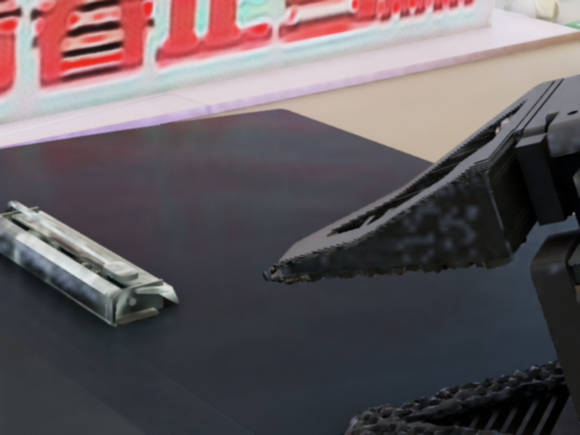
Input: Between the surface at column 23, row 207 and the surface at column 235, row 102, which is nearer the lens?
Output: The surface at column 23, row 207.
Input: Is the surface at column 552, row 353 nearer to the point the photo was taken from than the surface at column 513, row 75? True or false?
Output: True.
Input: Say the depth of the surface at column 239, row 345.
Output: Roughly 19.4 inches from the viewpoint.
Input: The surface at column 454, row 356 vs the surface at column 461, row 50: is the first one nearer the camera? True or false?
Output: True.
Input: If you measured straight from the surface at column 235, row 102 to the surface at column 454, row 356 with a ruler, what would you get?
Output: That's roughly 13.1 inches.
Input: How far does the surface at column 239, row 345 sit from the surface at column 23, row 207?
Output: Looks like 4.9 inches.
